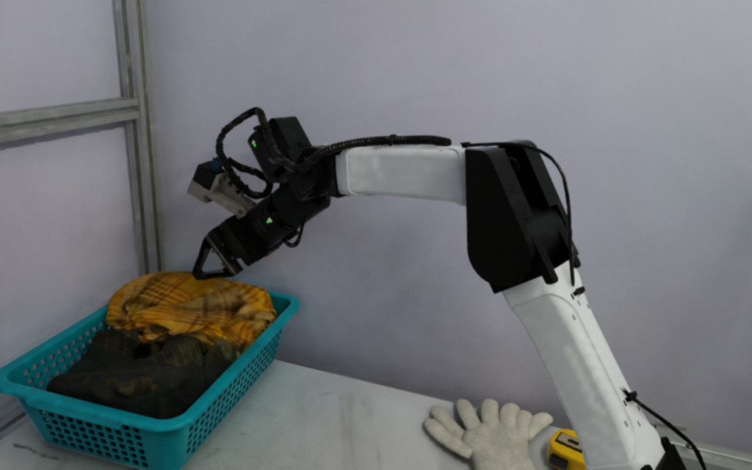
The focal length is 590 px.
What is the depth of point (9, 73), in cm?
71.8
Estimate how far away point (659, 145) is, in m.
0.726
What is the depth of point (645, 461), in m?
0.508
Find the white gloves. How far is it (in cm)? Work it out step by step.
Pixel: (508, 429)
Opposite edges: (430, 434), (536, 434)
Apparent size = 536 - 430 = 106 px
Actual size ≈ 14.5 cm
Depth = focal length × actual size / apparent size = 590 × 14.5 / 106 = 80.7 cm
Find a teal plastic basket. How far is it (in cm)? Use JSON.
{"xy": [172, 440], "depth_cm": 65.0}
